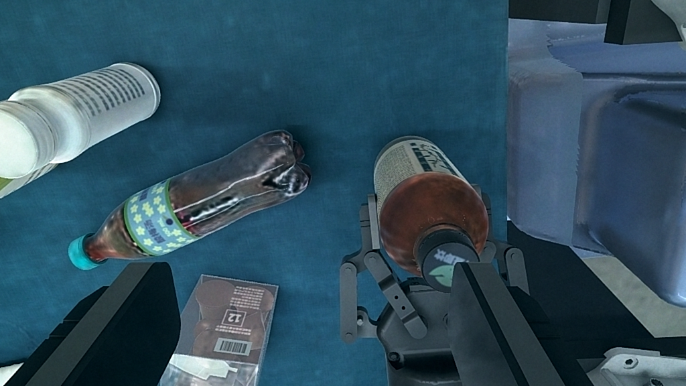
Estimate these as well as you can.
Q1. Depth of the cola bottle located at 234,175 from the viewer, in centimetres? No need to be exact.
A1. 36 cm

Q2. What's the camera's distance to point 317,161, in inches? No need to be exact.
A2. 16 in

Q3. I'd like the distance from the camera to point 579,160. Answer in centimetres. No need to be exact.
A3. 57 cm

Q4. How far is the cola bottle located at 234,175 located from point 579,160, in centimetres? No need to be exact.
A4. 46 cm

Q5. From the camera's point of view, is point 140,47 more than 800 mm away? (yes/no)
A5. no

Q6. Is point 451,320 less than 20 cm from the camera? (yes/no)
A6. yes

